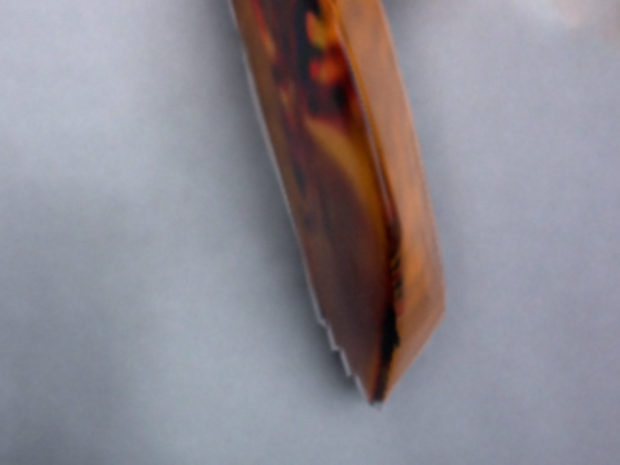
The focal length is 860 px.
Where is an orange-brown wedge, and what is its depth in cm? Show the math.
Pixel: (335, 201)
Opposite edges: (281, 188), (420, 152)
Apparent size = sqrt((420 - 281)^2 + (188 - 152)^2) = 144 px
Physical size: about 2.3 cm
Distance from the camera = focal length * physical size / apparent size = 860 * 2.3 / 144 = 13.7 cm
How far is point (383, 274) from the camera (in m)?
0.127
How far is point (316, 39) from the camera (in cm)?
11.4
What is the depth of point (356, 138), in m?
0.116
